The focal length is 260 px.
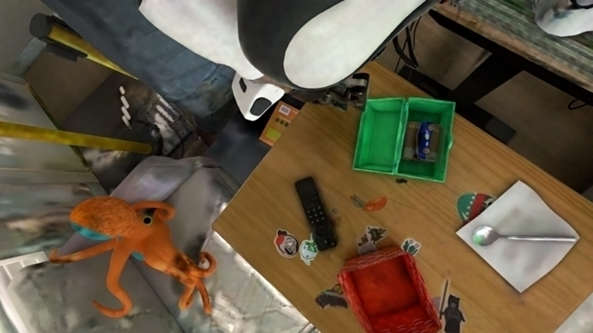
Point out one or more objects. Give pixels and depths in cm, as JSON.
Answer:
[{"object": "red container", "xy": [373, 277], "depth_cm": 51.9}, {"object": "yellow post", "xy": [147, 138], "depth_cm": 168.9}, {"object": "green lunch box", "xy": [376, 133], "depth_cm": 53.2}, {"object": "silver spoon", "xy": [478, 236], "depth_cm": 47.5}, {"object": "white sheet", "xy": [518, 202], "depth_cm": 47.2}, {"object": "black remote", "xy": [317, 227], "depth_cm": 53.7}]

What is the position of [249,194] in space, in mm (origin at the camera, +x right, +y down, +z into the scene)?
(-103, 62, 586)

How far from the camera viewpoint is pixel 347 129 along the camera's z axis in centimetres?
54.8

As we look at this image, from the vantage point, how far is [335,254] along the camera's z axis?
53.9 cm

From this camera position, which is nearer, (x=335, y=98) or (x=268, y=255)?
(x=335, y=98)

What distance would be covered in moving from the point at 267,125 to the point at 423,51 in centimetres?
95.2

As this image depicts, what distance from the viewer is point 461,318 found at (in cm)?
48.5

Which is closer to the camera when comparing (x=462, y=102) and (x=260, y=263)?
(x=260, y=263)

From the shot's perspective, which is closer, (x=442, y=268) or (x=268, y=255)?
(x=442, y=268)

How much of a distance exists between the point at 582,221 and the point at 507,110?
1.087m

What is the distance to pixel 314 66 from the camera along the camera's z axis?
167 mm

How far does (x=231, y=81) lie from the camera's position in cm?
71.1

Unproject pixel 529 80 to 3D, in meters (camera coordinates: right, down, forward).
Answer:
(1.144, -0.422, 1.300)

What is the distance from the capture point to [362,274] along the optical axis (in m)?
0.524

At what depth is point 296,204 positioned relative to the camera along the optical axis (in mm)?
563

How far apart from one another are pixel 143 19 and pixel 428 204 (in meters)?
0.638

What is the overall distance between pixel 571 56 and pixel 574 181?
2.971 ft

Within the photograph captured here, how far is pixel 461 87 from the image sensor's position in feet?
3.689
